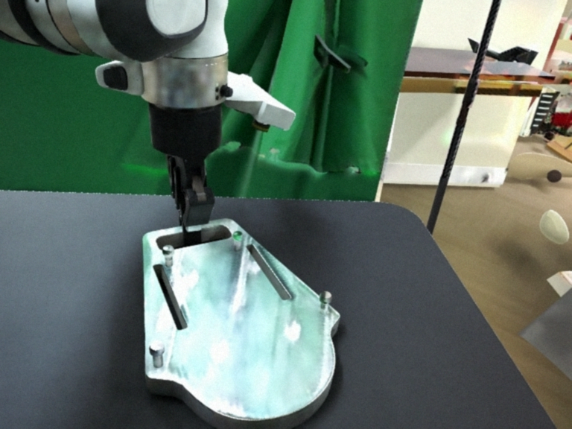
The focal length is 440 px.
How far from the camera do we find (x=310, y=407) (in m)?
0.355

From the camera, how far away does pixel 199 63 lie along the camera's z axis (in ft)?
1.333

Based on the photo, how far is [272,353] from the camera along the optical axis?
1.282 feet

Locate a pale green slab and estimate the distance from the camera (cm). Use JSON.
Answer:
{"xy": [284, 331], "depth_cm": 41.5}

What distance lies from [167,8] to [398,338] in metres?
0.364

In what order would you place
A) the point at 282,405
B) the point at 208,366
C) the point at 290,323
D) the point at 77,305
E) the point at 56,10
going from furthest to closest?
1. the point at 77,305
2. the point at 290,323
3. the point at 208,366
4. the point at 282,405
5. the point at 56,10

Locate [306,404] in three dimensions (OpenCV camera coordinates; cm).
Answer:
(1.6, 15.1, 35.0)

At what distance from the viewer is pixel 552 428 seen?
0.375 m

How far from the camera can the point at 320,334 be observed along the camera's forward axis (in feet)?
1.361

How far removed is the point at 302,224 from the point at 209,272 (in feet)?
0.603

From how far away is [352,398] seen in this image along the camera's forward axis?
384mm

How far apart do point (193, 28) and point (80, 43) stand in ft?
0.279

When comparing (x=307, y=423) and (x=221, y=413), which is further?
(x=307, y=423)

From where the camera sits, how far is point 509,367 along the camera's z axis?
429mm

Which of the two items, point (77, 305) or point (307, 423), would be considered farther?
point (77, 305)

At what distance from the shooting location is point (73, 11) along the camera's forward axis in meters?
0.303

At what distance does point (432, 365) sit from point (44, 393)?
13.55 inches

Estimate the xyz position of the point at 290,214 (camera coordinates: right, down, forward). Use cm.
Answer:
(0.6, 0.1, 63.9)
